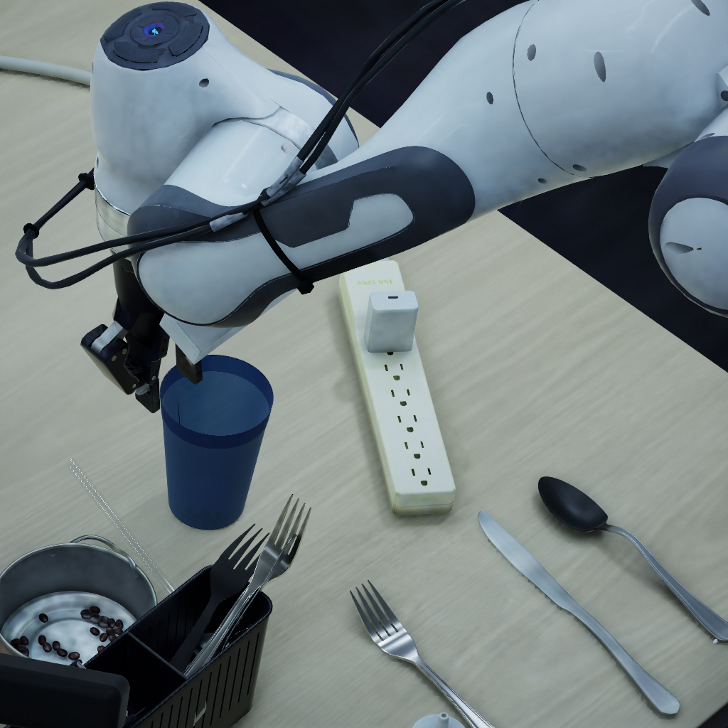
<question>I need the actual distance from the cream power strip near (401,448) to the white plug adapter near (381,316), not the on-screen one. In m, please. Just the number.</question>
<answer>0.11</answer>
<question>Give the depth of the metal cutlery near (626,662) relative to the camera. In m, please. Just the number.</question>
<answer>2.15</answer>
<question>Estimate the distance from the camera to the fork near (397,643). In m, please. Just the number.</question>
<answer>2.14</answer>
<question>Estimate how far from the lens the white plug adapter near (381,316) is. In m, please. Just the number.</question>
<answer>2.30</answer>
